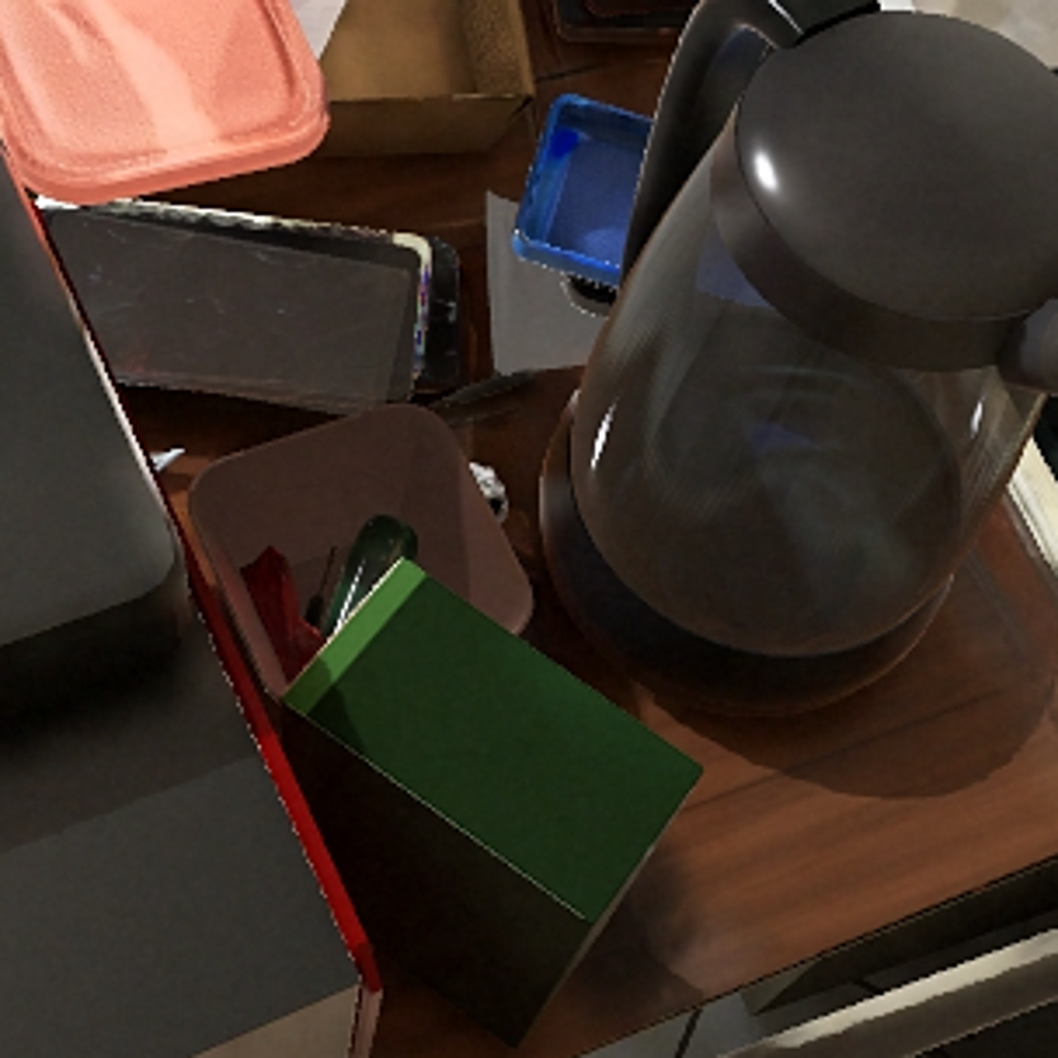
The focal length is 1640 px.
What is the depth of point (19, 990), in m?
0.365
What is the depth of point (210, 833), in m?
0.385
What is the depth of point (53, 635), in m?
0.369
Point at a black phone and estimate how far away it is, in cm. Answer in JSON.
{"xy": [398, 384], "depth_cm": 62.2}
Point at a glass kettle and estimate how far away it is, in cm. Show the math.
Pixel: (756, 516)
Edges: (732, 706), (951, 17)
Size in pixels = sqrt((951 - 732)**2 + (706 - 17)**2) = 723 px
True size ~ 23.5 cm
Depth = focal length * true size / size in pixels = 1640 * 23.5 / 723 = 53.3 cm
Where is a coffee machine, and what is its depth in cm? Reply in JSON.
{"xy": [15, 551], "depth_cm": 37.1}
